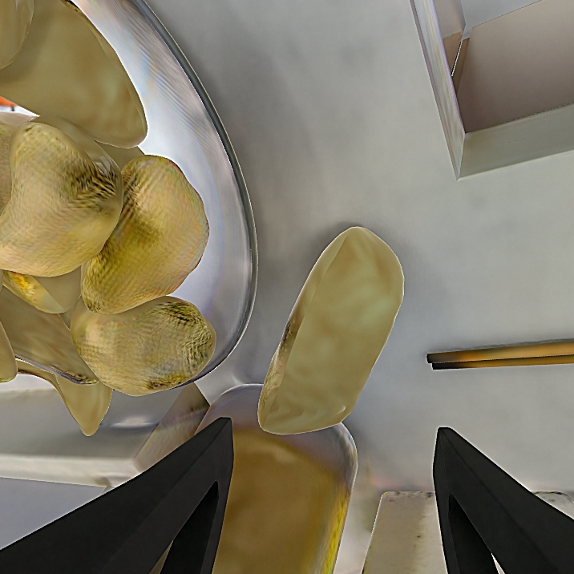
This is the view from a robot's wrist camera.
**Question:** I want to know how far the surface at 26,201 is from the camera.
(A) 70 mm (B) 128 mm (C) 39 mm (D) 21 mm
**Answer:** B

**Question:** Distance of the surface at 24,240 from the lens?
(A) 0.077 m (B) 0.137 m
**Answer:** B

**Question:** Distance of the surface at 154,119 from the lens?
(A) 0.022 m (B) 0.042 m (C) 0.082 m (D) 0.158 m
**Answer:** D

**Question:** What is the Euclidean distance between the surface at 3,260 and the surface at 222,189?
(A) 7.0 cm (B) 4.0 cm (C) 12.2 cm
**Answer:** A

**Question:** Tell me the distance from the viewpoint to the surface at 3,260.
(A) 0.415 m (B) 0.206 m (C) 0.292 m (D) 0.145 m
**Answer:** D

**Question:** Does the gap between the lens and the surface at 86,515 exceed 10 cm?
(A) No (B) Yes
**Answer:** A

